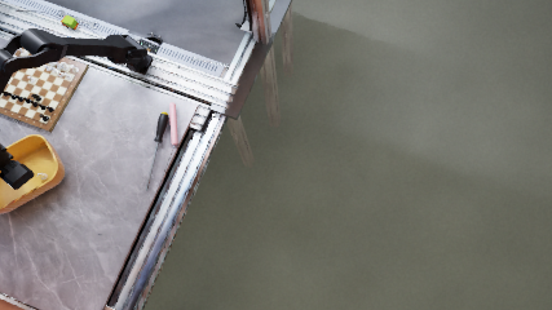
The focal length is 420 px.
the screwdriver at (x=160, y=128) further than 3 m from cam
(Y/N)
N.
How far from the camera would you say the pink rod at (x=173, y=113) is? Give it in m. Digits only.
1.32
Depth estimate for the point at (x=455, y=261), please. Give it in m. Digits only.
1.88
Straight-line distance, the screwdriver at (x=160, y=128) to the pink rod at (x=173, y=113)? Give it in m. Digits only.
0.06
What's the camera's distance to the point at (x=105, y=163)? Give it in m. Digits only.
1.30
I'm trying to figure out if the point at (x=83, y=137) or the point at (x=438, y=270) is closer to the camera. Which?
point at (x=83, y=137)
